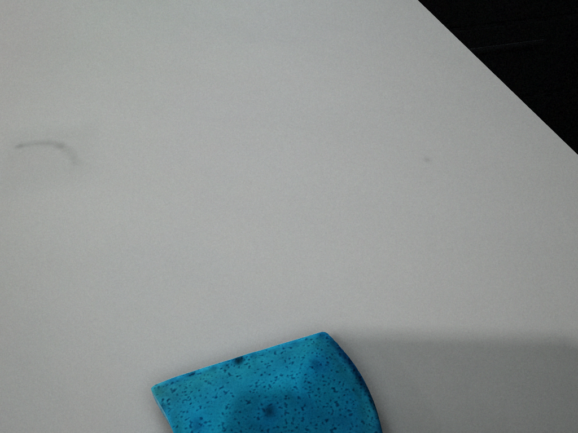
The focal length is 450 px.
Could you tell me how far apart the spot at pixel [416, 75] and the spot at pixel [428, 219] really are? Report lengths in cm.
13.2 centimetres.
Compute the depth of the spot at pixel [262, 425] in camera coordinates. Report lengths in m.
0.147 metres.
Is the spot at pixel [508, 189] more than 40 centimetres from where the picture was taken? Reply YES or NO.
NO.
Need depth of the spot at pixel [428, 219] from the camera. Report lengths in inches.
9.0 inches.
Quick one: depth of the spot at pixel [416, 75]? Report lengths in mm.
312 millimetres.
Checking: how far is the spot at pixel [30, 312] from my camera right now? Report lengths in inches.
7.5 inches.
